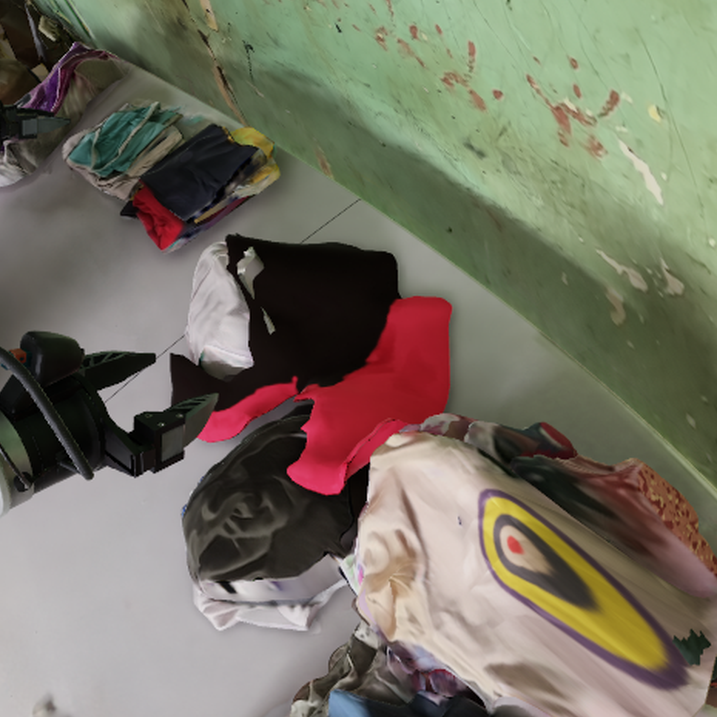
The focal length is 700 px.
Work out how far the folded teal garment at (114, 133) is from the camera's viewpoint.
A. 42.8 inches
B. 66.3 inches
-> A. 42.8 inches
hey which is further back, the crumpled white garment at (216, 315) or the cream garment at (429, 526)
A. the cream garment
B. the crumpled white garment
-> B. the crumpled white garment
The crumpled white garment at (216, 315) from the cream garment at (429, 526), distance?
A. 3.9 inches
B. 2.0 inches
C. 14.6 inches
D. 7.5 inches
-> C. 14.6 inches
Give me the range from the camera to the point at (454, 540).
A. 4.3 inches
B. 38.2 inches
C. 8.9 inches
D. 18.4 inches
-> D. 18.4 inches
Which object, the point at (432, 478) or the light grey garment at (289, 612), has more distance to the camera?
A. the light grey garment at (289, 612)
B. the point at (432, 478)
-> A. the light grey garment at (289, 612)
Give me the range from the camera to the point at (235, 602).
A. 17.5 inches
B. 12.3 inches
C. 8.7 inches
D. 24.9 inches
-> D. 24.9 inches
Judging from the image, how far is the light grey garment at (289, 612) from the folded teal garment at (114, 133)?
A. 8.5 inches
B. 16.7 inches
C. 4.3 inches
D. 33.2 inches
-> D. 33.2 inches
